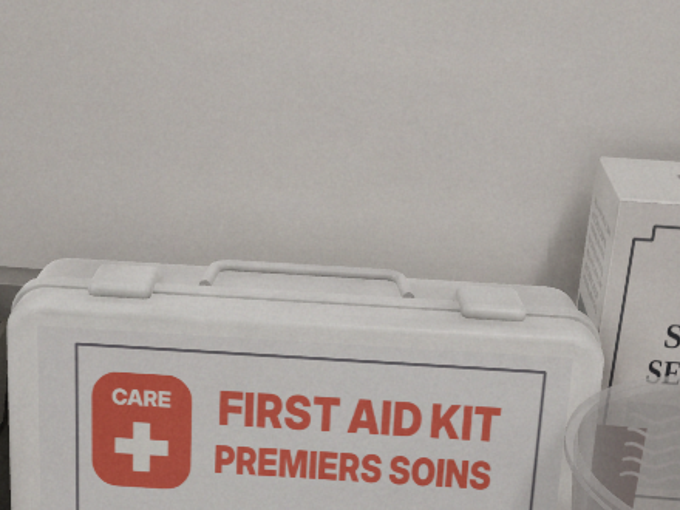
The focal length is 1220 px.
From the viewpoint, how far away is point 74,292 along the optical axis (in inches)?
16.39

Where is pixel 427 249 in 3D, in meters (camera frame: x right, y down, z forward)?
(0.035, -0.002, 0.495)

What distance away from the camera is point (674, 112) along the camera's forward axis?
471 mm

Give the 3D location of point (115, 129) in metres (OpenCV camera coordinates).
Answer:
(-0.089, -0.050, 0.482)

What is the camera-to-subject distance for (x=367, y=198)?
0.488 metres

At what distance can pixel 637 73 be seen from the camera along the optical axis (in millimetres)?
466

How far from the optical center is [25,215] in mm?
497

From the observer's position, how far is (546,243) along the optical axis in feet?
1.614

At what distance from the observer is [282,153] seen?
1.585 ft

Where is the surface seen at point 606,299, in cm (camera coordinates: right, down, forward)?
(9.1, 1.5, 42.2)

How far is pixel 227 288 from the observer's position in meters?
0.426

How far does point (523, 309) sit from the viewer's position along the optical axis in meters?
0.415
